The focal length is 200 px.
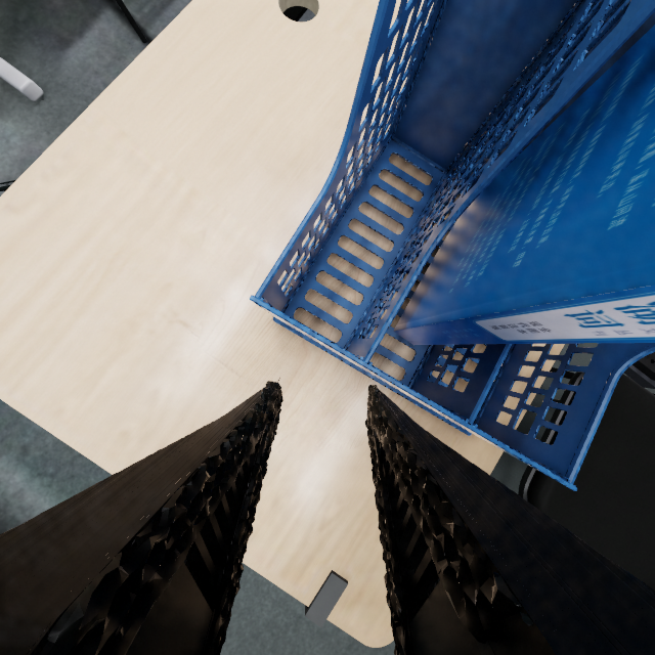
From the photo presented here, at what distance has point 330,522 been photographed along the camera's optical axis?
0.699 ft

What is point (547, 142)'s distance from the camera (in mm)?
136

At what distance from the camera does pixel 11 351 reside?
20.1cm

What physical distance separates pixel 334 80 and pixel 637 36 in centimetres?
24.9

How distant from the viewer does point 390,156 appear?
240 mm

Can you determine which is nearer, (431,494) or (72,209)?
(431,494)

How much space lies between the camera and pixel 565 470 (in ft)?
0.47

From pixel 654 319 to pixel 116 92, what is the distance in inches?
17.60

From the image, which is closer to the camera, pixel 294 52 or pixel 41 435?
pixel 294 52

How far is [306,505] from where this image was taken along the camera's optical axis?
21.3cm

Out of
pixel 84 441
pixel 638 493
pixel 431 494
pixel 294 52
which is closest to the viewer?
pixel 431 494

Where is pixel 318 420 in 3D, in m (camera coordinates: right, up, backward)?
(-0.009, -0.100, -0.219)

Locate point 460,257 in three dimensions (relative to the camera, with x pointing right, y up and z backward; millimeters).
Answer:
(106, 56, -163)

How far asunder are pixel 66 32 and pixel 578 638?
178.3 centimetres

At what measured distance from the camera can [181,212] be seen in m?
0.22

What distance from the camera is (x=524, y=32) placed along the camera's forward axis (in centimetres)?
13.9

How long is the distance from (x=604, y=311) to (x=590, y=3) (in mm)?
189
